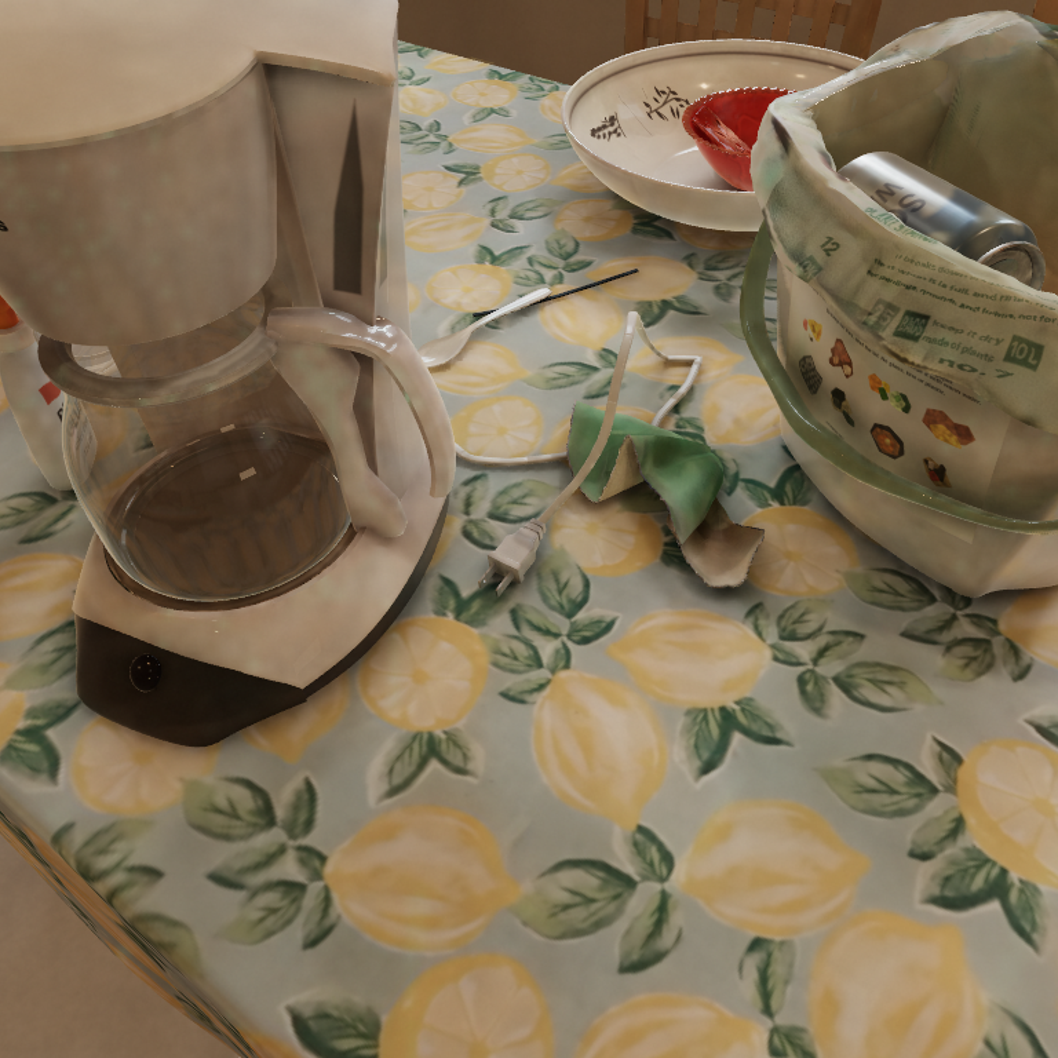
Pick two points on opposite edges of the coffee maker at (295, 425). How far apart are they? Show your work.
Actual size ≈ 18.1 cm
Endpoints: (70, 479), (439, 392)
Apparent size = √((439 − 70)² + (479 − 392)²) = 379 px
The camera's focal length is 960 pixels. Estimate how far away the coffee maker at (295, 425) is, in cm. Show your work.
Distance = focal length × actual size / apparent size = 960 × 18.1 / 379 = 45.8 cm
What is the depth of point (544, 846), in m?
0.462
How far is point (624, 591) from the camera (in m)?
0.572
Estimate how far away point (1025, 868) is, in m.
0.450
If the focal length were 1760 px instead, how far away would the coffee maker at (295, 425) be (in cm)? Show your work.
Distance = focal length × actual size / apparent size = 1760 × 18.1 / 379 = 84.1 cm
